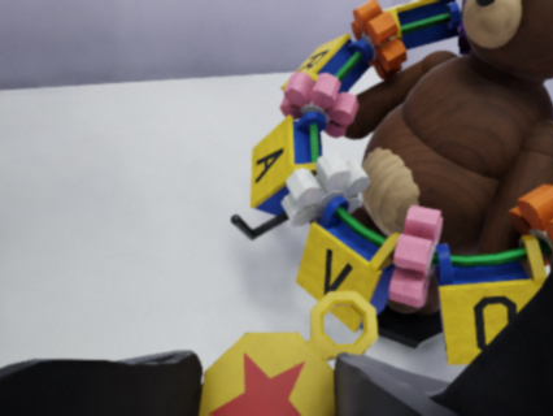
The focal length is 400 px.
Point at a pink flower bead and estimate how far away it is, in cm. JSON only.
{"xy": [413, 272], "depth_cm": 17.0}
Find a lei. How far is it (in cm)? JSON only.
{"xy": [296, 157], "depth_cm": 22.1}
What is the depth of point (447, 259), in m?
0.170
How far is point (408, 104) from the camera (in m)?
0.223
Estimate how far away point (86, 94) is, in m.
0.391
